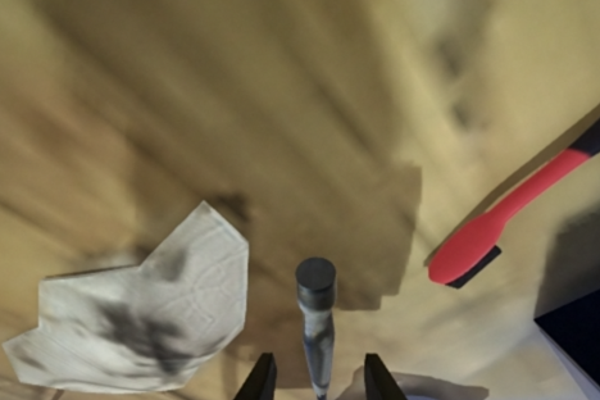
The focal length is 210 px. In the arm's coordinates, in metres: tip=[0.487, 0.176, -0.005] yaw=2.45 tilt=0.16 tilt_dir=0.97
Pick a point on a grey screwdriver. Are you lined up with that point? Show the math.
Grey screwdriver: at (319, 359)
Where the gripper would land: (319, 340)
Offset right in the picture ≈ 0.000 m
Offset up in the picture ≈ -0.016 m
Picture right, in the arm's axes = (cos(yaw), sin(yaw)) = (cos(2.45), sin(2.45)) = (-0.770, 0.638)
Picture up, in the arm's axes = (-sin(yaw), cos(yaw)) = (-0.638, -0.770)
Move = offset right × picture right + offset up × picture up = 0.000 × (-0.770, 0.638) + (-0.016) × (-0.638, -0.770) = (0.010, 0.012) m
New position = tip + move = (0.487, 0.176) + (0.010, 0.012) = (0.497, 0.188) m
Length of the move = √(0.010² + 0.012²) = 0.016 m
Lined up (within 0.02 m)? 0.016 < 0.02, so yes
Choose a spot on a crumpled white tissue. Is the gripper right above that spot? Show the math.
Crumpled white tissue: at (183, 305)
Where the gripper would land: (319, 340)
Offset right in the picture ≈ -0.060 m
Offset up in the picture ≈ 0.016 m
Picture right, in the arm's axes = (cos(yaw), sin(yaw)) = (cos(2.45), sin(2.45)) = (-0.770, 0.638)
Picture up, in the arm's axes = (-sin(yaw), cos(yaw)) = (-0.638, -0.770)
Move = offset right × picture right + offset up × picture up = -0.060 × (-0.770, 0.638) + 0.016 × (-0.638, -0.770) = (0.036, -0.051) m
New position = tip + move = (0.487, 0.176) + (0.036, -0.051) = (0.523, 0.125) m
Length of the move = √(0.036² + (-0.051)²) = 0.062 m
Lined up (within 0.02 m)? 0.062 ≥ 0.02, so no
